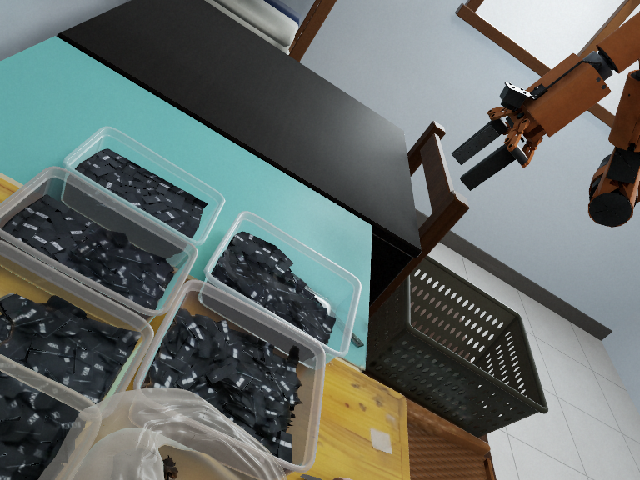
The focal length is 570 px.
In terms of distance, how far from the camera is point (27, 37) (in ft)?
2.850

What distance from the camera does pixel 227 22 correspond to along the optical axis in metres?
1.348

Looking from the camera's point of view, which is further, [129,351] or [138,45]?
[138,45]

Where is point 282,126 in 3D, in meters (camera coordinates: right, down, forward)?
(-0.070, -0.214, 1.071)

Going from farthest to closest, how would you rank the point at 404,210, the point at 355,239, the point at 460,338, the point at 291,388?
the point at 460,338
the point at 404,210
the point at 355,239
the point at 291,388

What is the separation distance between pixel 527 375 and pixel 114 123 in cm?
91.2

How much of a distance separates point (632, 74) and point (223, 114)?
0.610 m

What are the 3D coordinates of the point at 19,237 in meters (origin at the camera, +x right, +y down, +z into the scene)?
(-0.266, -0.002, 0.503)

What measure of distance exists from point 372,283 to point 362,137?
38.3cm

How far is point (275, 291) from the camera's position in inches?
25.29

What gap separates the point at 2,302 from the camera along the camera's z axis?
0.457 m

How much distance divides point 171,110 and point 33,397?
591 millimetres

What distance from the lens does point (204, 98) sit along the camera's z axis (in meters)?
0.968

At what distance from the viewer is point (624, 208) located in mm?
807

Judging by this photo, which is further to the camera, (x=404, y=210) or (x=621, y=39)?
(x=404, y=210)

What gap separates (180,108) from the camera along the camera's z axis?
0.901 meters

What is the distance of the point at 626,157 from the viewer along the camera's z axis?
76.8 cm

